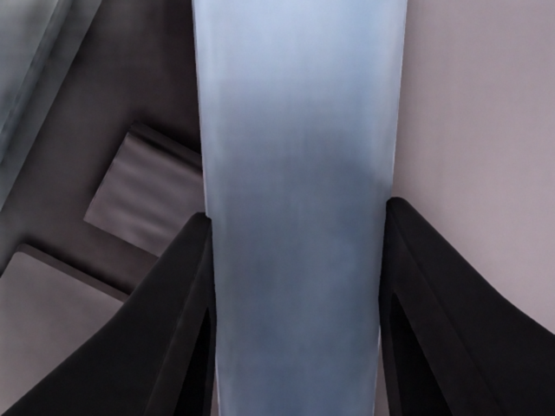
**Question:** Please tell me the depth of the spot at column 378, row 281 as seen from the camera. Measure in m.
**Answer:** Maybe 0.106 m.

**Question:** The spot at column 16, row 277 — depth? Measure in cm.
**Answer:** That's 17.5 cm.

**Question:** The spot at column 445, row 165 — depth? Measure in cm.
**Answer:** Roughly 10.8 cm from the viewpoint.

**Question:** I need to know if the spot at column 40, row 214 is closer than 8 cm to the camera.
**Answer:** no

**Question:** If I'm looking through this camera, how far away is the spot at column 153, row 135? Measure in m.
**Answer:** About 0.159 m.

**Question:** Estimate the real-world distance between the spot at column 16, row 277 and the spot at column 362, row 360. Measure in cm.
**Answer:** Close to 10.4 cm.

